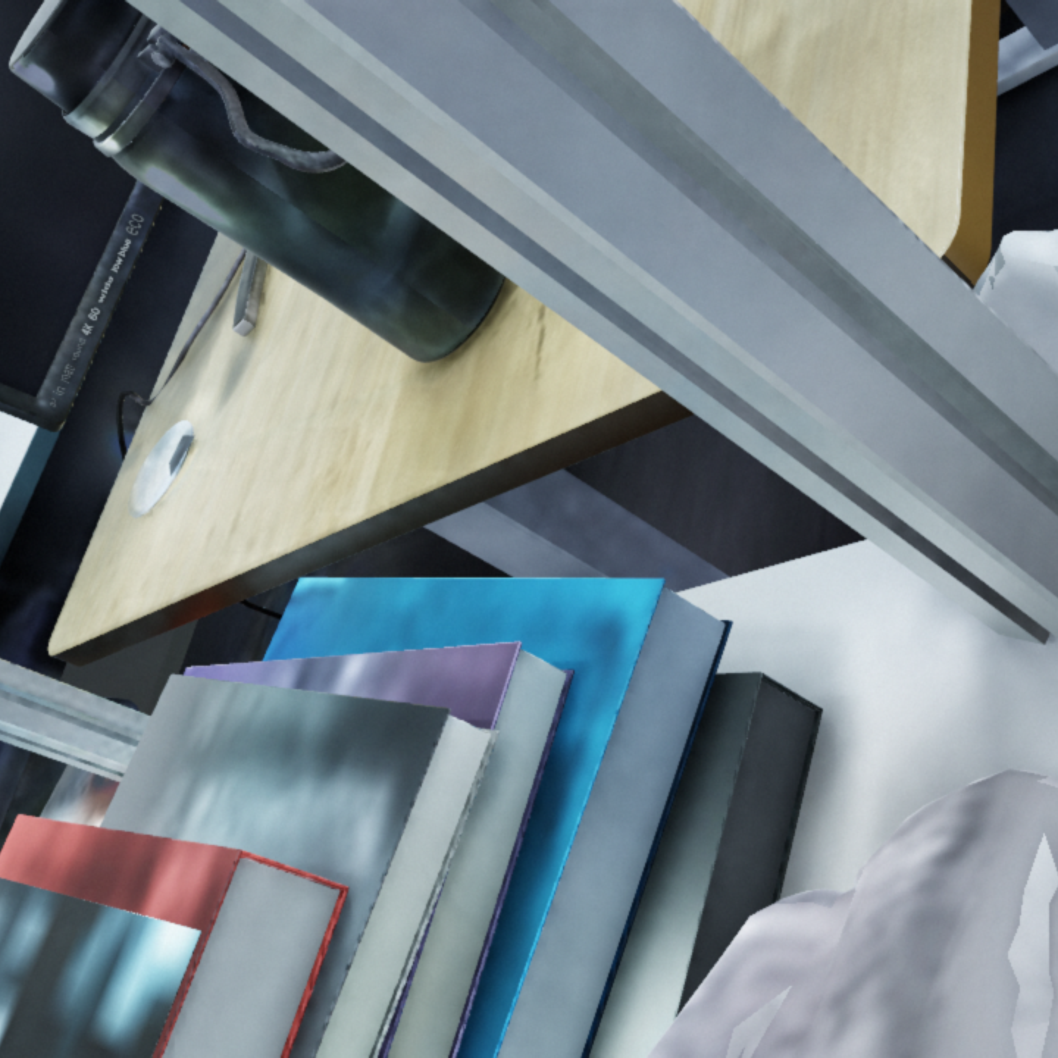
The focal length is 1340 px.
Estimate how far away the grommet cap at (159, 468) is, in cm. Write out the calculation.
Real size: about 7.6 cm
Edges: (132, 516), (188, 421)
Apparent size = sqrt((188 - 132)^2 + (516 - 421)^2) = 110 px
Depth = focal length * real size / apparent size = 1340 * 7.6 / 110 = 92.6 cm
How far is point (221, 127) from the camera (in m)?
0.60
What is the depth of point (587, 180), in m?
0.27
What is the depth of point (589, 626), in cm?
47.0
